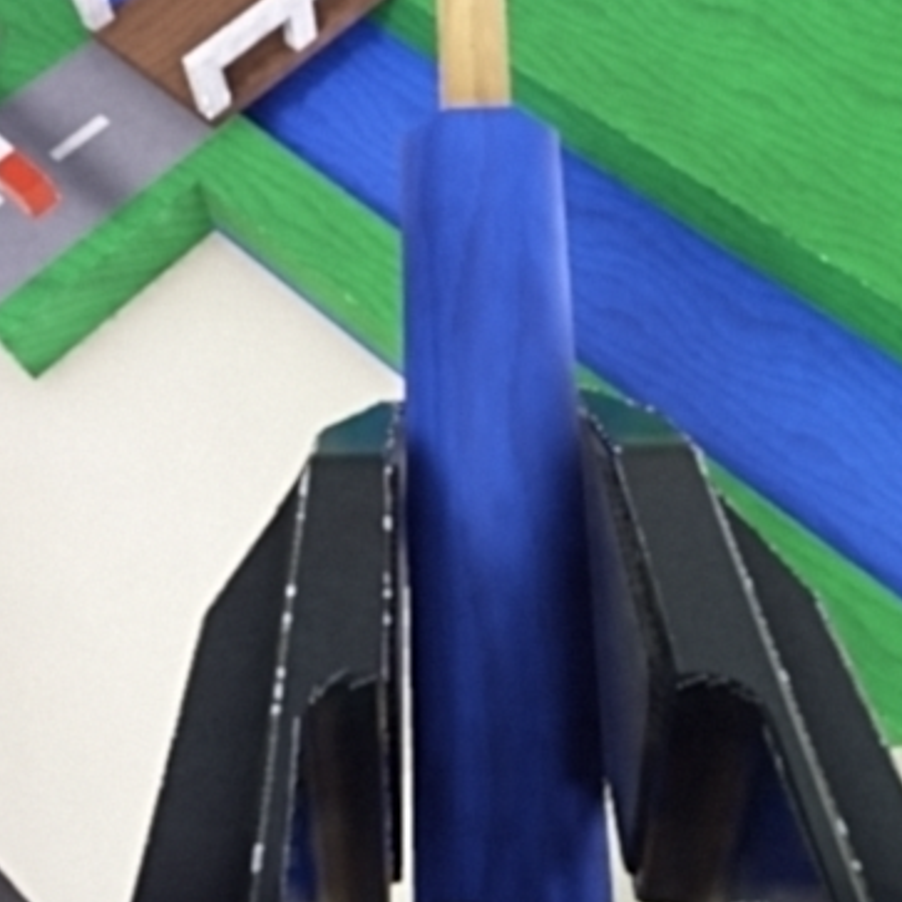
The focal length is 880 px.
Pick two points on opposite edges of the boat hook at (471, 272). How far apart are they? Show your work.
Physical span ≈ 1.8 cm
Endpoints: (402, 274), (568, 271)
Span in the image = √((568 - 402)² + (274 - 271)²) = 166 px
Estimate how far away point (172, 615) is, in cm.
23.4
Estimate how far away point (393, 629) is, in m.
0.062
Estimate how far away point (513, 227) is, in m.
0.091
